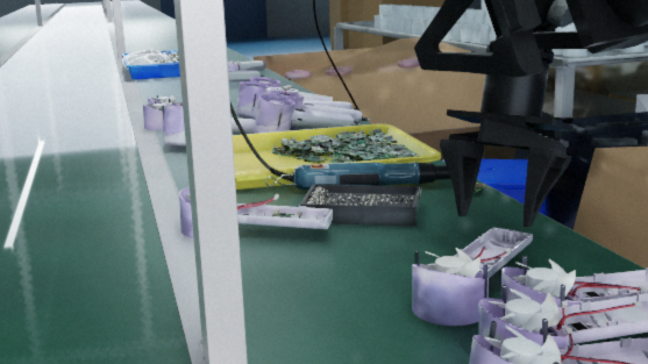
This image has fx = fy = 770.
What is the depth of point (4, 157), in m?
1.318
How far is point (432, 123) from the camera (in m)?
2.250
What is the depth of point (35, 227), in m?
0.939
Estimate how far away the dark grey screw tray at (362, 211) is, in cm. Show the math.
Physical size ≈ 13.6 cm
Opposite edges: (300, 203), (418, 206)
Apparent size = √((418 - 300)² + (206 - 203)²) = 118 px
Distance = focal length × physical size / apparent size = 770 × 13.6 / 118 = 88.7 cm
